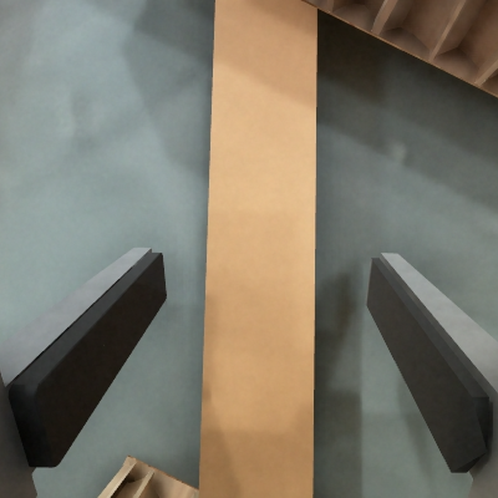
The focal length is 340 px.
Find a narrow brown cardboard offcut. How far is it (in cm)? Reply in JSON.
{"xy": [242, 216], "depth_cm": 8.1}
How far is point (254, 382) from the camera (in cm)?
7.8
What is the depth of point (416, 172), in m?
0.11
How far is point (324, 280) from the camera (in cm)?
10.6
